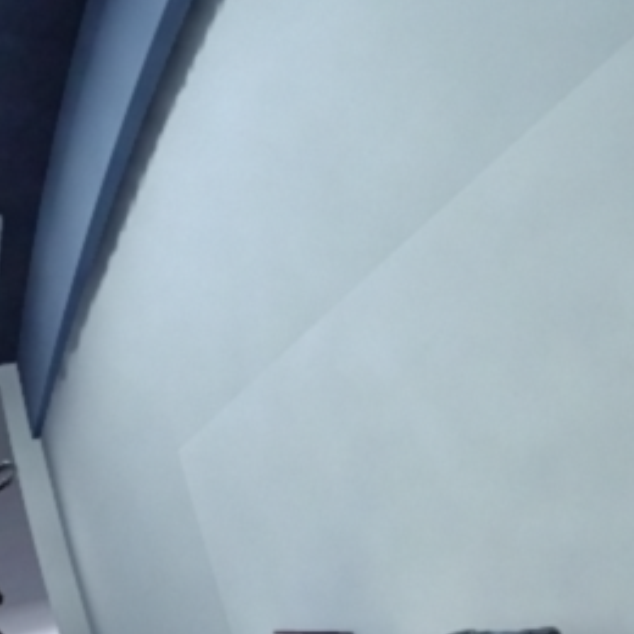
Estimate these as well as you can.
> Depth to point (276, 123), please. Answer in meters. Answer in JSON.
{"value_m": 1.340}
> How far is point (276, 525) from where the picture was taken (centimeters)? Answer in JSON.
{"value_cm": 152.3}
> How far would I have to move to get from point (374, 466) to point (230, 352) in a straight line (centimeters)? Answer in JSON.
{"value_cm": 60.6}
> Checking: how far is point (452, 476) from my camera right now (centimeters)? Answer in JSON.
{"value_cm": 100.6}
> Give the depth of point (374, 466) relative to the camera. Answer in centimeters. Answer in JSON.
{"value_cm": 117.9}
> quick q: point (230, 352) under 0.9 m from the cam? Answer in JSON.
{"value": false}
